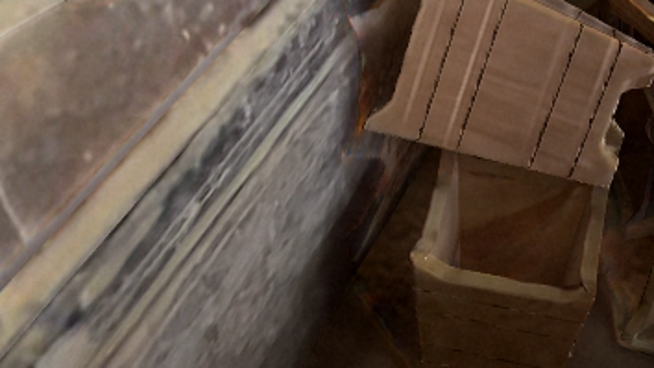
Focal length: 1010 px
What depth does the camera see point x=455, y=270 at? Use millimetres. 424 mm
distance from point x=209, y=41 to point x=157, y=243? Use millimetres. 80 mm
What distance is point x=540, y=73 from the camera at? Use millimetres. 422 mm
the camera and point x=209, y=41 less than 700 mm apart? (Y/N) Y
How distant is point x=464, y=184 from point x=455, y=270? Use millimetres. 67 mm
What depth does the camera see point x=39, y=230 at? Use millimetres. 324 mm
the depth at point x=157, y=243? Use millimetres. 361 mm
